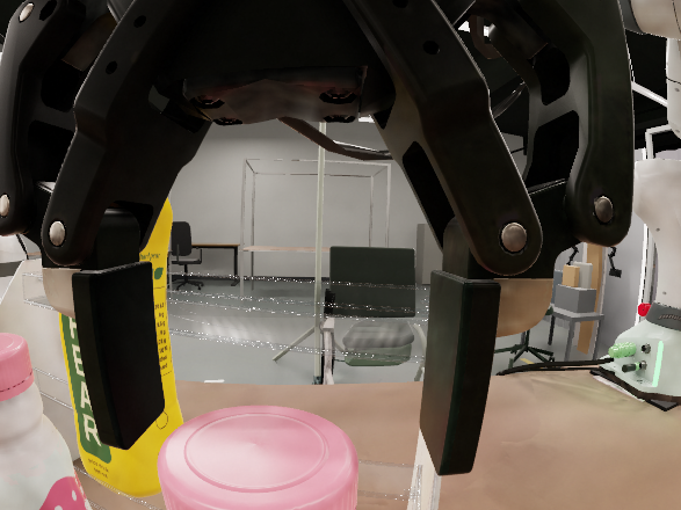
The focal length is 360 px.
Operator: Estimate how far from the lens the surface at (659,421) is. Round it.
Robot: 34 cm.
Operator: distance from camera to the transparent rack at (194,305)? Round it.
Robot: 19 cm.
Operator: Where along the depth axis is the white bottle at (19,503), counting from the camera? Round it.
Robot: 7 cm.
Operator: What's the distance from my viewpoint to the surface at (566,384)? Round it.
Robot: 51 cm.
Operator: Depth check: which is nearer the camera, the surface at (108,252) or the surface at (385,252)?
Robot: The surface at (108,252).
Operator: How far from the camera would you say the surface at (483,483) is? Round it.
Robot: 29 cm.
